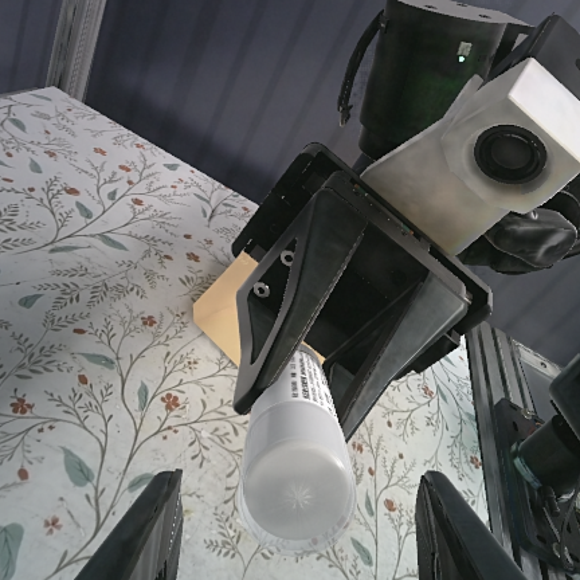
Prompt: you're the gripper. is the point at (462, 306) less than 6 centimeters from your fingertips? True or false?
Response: False.

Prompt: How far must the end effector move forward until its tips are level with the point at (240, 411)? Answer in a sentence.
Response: Measured along the approach axis, the fingertips are short of the point at (240, 411) by 4.5 centimeters.

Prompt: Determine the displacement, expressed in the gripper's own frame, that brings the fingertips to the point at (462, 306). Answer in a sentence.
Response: The hand-frame displacement from the fingertips to the point at (462, 306) is 6.0 centimeters right, 1.4 centimeters down and 9.1 centimeters forward.

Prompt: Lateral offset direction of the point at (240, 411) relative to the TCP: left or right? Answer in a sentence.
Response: Aligning the TCP with the point at (240, 411) requires a shift to the left.

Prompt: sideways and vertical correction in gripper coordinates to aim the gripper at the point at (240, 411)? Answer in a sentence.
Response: The sideways and vertical offset from the gripper's axis to the point at (240, 411) is 1.7 centimeters left and 2.1 centimeters down.

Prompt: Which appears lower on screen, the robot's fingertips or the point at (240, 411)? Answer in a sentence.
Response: In the picture, the robot's fingertips appear lower than the point at (240, 411).

